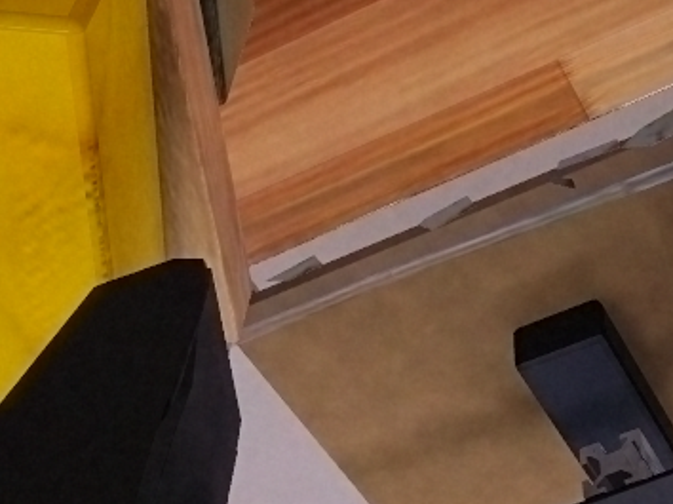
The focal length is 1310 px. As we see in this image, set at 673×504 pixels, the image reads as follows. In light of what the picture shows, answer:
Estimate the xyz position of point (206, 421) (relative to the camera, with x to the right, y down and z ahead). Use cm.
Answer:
(-1.1, 1.5, 11.7)

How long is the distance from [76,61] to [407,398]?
72.7 cm

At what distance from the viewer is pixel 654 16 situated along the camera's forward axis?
10.74 inches

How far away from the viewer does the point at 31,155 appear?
0.493ft

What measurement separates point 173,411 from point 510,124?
0.647 ft

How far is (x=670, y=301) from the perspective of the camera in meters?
0.789

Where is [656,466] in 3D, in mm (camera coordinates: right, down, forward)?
(96, 65, 387)

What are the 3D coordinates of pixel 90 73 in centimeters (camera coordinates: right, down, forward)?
(-2.6, -1.9, 14.4)

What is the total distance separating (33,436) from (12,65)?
5.2 centimetres

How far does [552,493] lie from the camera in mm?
901

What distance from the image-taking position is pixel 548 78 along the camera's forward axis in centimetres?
28.5

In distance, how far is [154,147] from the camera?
0.596 ft

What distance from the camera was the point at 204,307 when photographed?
0.119m

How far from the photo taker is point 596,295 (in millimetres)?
791

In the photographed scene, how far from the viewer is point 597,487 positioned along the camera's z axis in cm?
37.9

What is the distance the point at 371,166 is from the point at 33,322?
5.71 inches

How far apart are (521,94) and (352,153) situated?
41 millimetres

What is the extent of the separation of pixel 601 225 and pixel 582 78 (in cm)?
48.5
